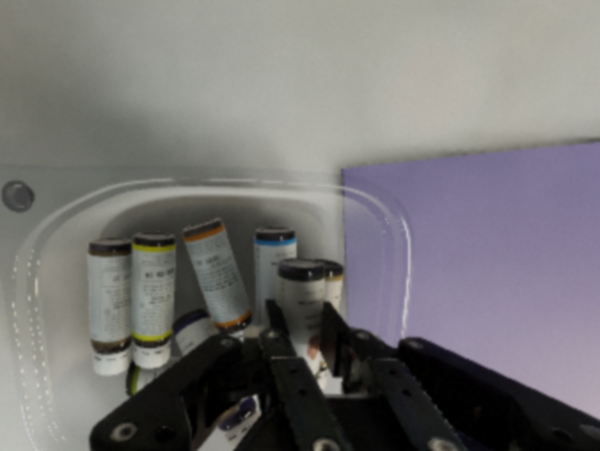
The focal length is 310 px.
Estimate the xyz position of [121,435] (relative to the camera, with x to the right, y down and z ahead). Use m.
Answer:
(-0.042, 0.049, 0.062)

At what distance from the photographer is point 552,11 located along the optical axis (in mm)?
207

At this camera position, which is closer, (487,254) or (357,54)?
(357,54)

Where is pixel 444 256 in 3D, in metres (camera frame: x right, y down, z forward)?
(0.086, 0.021, 0.215)

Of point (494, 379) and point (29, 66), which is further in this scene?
point (29, 66)

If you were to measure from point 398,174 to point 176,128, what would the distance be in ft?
0.437

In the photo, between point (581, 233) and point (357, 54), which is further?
point (581, 233)

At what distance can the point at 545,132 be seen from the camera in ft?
0.714

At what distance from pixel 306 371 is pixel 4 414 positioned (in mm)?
237

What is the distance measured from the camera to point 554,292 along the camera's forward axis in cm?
23.4

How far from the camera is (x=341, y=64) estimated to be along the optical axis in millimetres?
187

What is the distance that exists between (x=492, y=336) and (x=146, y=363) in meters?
0.226

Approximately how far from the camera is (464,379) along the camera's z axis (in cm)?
10.9

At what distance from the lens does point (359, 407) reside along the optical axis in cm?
9.0

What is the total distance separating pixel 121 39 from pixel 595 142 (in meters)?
0.278

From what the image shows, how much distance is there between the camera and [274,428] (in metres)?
0.076

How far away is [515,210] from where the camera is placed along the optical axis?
21.9 cm

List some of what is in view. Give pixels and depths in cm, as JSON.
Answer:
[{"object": "white bottle", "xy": [107, 297], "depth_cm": 15.1}]
